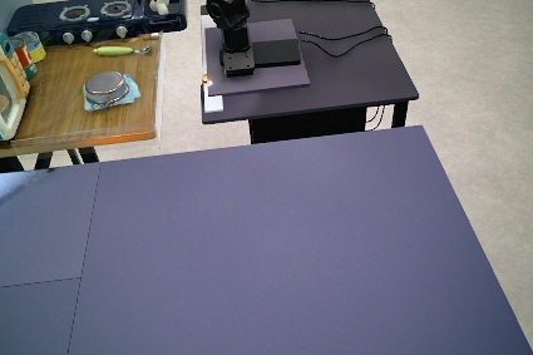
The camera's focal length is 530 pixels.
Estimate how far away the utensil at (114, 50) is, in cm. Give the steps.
Actual size ≈ 14.6 cm
Opposite edges: (92, 51), (150, 49)
Apparent size = sqrt((150 - 92)^2 + (51 - 49)^2) = 58 px
Distance = focal length * actual size / apparent size = 530 * 14.6 / 58 = 133.4 cm
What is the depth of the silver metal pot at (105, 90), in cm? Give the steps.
Actual size ≈ 9.5 cm
Opposite edges: (86, 98), (124, 79)
Apparent size = sqrt((124 - 86)^2 + (98 - 79)^2) = 42 px
Distance = focal length * actual size / apparent size = 530 * 9.5 / 42 = 119.9 cm
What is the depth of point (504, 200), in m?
1.807
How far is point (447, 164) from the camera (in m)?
1.943
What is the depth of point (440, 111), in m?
2.160
